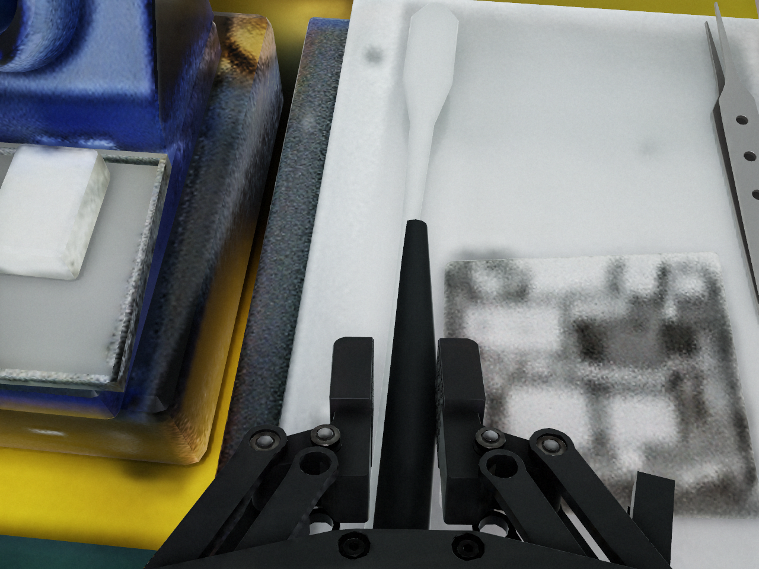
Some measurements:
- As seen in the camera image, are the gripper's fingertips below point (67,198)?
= yes
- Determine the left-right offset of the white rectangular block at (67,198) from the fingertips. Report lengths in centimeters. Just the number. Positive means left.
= +8.1
